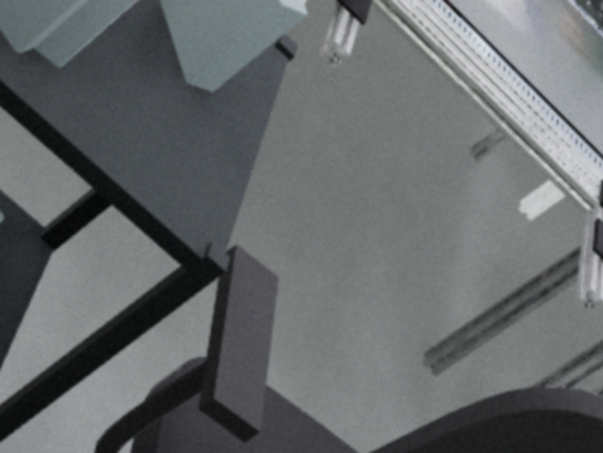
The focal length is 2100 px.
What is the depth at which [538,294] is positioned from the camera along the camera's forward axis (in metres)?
3.948

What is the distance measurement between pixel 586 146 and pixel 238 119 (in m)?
1.214

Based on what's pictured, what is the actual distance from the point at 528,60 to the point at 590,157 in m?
0.178

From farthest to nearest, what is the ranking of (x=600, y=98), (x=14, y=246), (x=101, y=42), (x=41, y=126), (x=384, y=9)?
(x=600, y=98) > (x=384, y=9) > (x=14, y=246) > (x=101, y=42) > (x=41, y=126)

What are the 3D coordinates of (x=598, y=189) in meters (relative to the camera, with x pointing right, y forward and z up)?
(0.451, 3.180, 0.056)

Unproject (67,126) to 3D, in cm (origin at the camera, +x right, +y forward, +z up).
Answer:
(-21.2, 191.4, 9.1)

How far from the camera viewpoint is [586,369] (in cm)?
370.7

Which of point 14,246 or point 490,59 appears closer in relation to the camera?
point 14,246

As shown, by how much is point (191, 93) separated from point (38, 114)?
0.801 ft

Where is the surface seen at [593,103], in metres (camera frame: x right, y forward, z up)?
(0.466, 3.339, 0.195)

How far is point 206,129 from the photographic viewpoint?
6.835 ft

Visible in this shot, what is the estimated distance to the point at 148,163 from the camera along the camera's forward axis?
77.78 inches

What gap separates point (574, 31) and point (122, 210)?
165.9 centimetres

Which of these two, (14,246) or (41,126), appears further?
(14,246)

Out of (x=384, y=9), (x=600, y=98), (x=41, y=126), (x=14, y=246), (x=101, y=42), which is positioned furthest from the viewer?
(x=600, y=98)

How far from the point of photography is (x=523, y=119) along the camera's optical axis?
312.0 centimetres

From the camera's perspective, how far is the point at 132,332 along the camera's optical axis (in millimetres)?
2015

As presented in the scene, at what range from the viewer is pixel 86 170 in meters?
1.919

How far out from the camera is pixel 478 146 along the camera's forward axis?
4.700 metres

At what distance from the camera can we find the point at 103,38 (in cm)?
203.8

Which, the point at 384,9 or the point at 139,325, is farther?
the point at 384,9

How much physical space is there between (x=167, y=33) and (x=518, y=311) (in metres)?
1.958

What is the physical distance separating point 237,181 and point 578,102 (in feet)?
4.367
